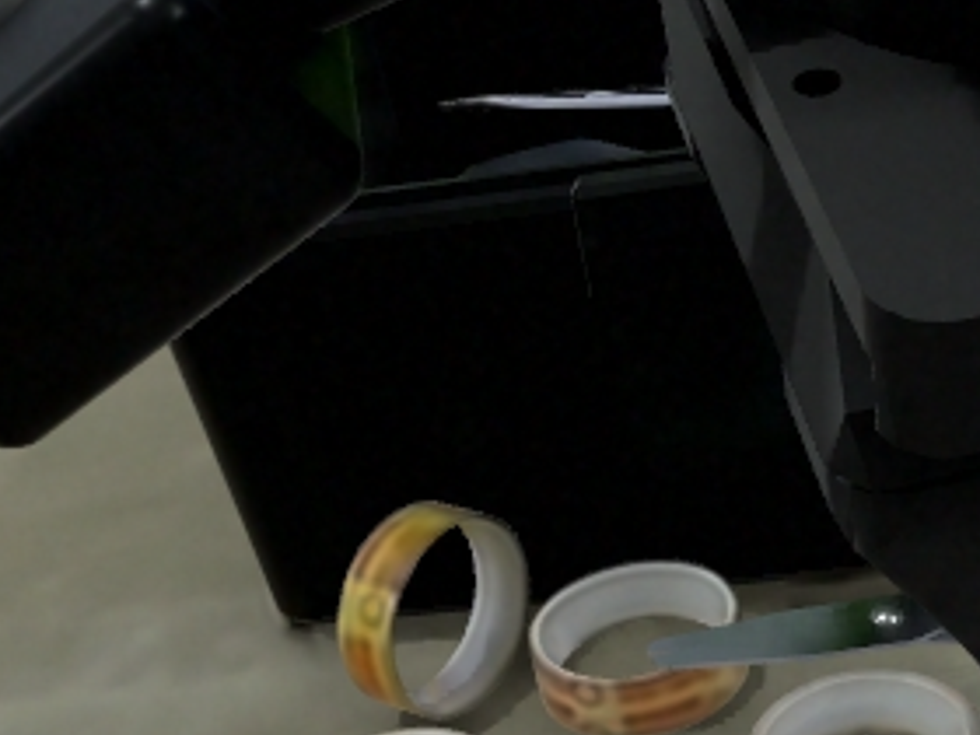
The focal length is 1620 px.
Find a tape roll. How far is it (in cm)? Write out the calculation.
Pixel: (498, 642)
Opposite edges: (400, 710), (466, 511)
Size in the image = √((466 - 400)² + (710 - 511)²) = 210 px
True size ≈ 3.5 cm
Distance = focal length × true size / size in the image = 1620 × 3.5 / 210 = 27.0 cm
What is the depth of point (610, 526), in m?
0.293
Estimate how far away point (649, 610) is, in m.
0.295
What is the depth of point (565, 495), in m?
0.290
